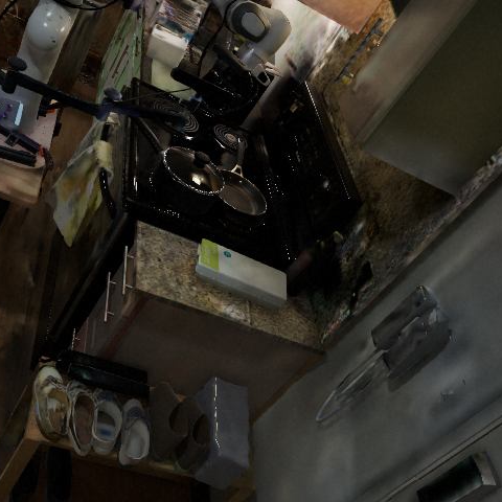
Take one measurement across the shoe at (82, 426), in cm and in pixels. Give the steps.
Actual size ≈ 20.0 cm
Endpoints: (81, 383), (83, 455)
Size in pixels = sqrt((83 - 81)^2 + (455 - 383)^2) = 72 px
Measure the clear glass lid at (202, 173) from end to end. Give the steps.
Actual size ≈ 20.1 cm
Endpoints: (164, 154), (223, 184)
Size in pixels = sqrt((223 - 164)^2 + (184 - 154)^2) = 66 px
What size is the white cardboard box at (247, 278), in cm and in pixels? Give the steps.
Actual size ≈ 28.7 cm
Endpoints: (197, 257), (286, 295)
Size in pixels = sqrt((286 - 197)^2 + (295 - 257)^2) = 97 px
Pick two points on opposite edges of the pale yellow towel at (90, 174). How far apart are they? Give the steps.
Actual size ≈ 32.4 cm
Endpoints: (57, 224), (110, 144)
Size in pixels = sqrt((110 - 57)^2 + (224 - 144)^2) = 96 px
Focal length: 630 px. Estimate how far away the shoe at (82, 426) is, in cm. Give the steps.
Distance = focal length * actual size / size in pixels = 630 * 20.0 / 72 = 175.0 cm
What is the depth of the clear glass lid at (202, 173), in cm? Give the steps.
Distance = focal length * actual size / size in pixels = 630 * 20.1 / 66 = 191.9 cm
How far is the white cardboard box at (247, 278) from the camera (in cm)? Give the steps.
Distance = focal length * actual size / size in pixels = 630 * 28.7 / 97 = 186.4 cm
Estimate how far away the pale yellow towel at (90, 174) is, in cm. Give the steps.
Distance = focal length * actual size / size in pixels = 630 * 32.4 / 96 = 212.6 cm
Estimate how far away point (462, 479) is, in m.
1.267
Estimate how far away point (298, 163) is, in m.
2.149
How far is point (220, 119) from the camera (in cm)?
247.6
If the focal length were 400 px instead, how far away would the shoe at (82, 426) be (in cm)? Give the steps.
Distance = focal length * actual size / size in pixels = 400 * 20.0 / 72 = 111.1 cm
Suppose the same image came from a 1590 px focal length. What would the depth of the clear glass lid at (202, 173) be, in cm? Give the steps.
Distance = focal length * actual size / size in pixels = 1590 * 20.1 / 66 = 484.2 cm
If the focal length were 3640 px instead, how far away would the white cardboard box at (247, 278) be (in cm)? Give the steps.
Distance = focal length * actual size / size in pixels = 3640 * 28.7 / 97 = 1077.0 cm
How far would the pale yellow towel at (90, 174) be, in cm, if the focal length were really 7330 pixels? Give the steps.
Distance = focal length * actual size / size in pixels = 7330 * 32.4 / 96 = 2473.9 cm
